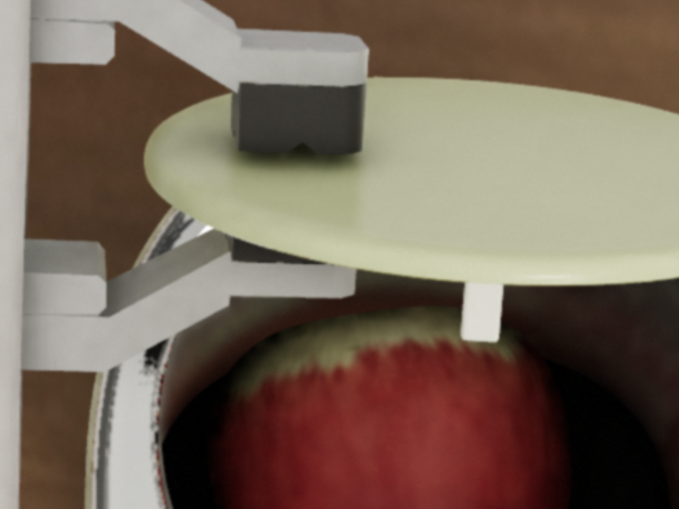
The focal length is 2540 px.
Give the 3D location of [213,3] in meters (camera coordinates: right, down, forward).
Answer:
(-0.029, -0.058, 0.586)

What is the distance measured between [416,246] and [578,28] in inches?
10.84

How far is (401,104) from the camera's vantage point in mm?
385

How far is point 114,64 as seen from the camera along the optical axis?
0.584m

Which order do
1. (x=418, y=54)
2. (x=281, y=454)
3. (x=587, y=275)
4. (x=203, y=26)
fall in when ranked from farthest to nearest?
(x=418, y=54) → (x=281, y=454) → (x=203, y=26) → (x=587, y=275)

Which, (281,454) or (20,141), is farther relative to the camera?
(281,454)

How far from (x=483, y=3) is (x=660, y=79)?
4.4 cm

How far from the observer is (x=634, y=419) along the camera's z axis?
562 millimetres

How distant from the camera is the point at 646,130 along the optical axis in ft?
1.244

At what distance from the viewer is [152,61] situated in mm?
584

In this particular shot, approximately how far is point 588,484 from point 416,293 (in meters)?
0.070

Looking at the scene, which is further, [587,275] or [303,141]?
[303,141]

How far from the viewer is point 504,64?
584mm

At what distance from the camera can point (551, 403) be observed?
50.9 centimetres

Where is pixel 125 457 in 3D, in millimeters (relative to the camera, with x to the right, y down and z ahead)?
(-35, 33, 411)

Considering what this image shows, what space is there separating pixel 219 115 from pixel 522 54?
221 millimetres

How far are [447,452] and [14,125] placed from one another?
0.173 metres

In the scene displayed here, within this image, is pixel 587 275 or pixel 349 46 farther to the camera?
pixel 349 46

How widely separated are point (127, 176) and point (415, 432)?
123 mm

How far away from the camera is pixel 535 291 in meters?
0.507

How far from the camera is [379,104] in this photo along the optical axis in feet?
1.262

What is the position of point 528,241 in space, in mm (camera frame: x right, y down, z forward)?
(24, -2, 323)

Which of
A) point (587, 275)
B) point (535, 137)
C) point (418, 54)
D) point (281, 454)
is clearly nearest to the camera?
point (587, 275)
